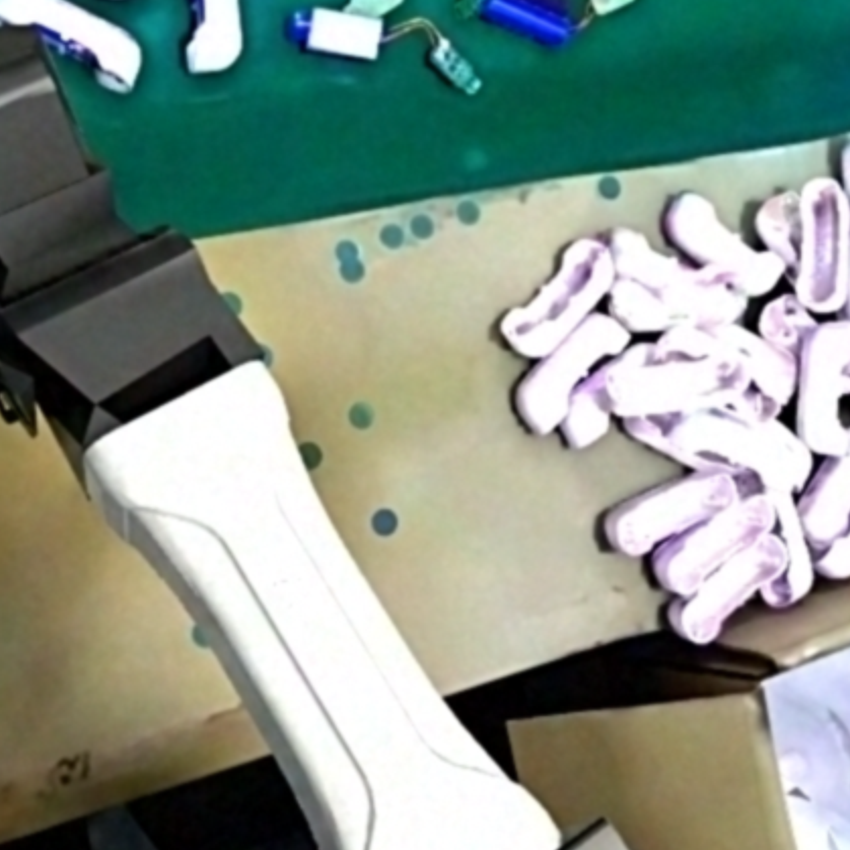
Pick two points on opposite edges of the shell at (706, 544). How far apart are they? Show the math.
True span ≈ 9.4 cm
Opposite edges: (659, 582), (766, 497)
Span in pixels = √((766 − 659)² + (582 − 497)²) = 137 px
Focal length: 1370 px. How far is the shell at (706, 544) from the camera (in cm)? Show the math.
Depth = focal length × true span ÷ span in pixels = 1370 × 9.4 ÷ 137 = 94.0 cm
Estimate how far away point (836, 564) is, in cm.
92.5
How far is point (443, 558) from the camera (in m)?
0.85
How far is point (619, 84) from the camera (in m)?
0.97
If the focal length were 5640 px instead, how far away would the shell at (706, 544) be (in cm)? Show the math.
Depth = focal length × true span ÷ span in pixels = 5640 × 9.4 ÷ 137 = 387.0 cm
